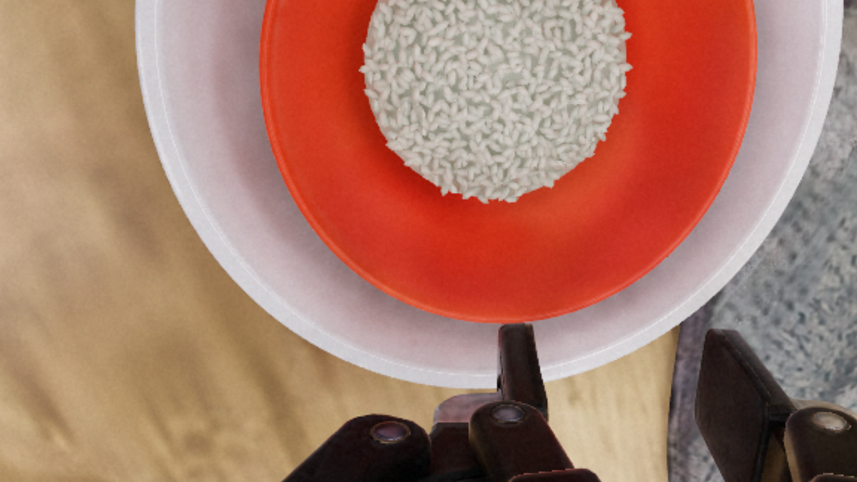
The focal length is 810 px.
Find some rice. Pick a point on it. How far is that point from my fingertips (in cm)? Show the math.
Where the fingertips would meet: pixel (614, 366), depth ≈ 17.3 cm
Rice: pixel (496, 81), depth ≈ 20.3 cm
Ahead = object depth - fingertip depth = 20.3 - 17.3 = 3.0 cm
Right of the fingertips ≈ -2.5 cm
Down from the fingertips ≈ -7.0 cm
Distance = √(ahead² + right² + down²) = √(3.0² + (-2.5)² + (-7.0)²) = 8.0 cm
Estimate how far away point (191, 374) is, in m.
0.253
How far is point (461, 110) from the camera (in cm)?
20.5
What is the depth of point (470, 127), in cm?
20.7
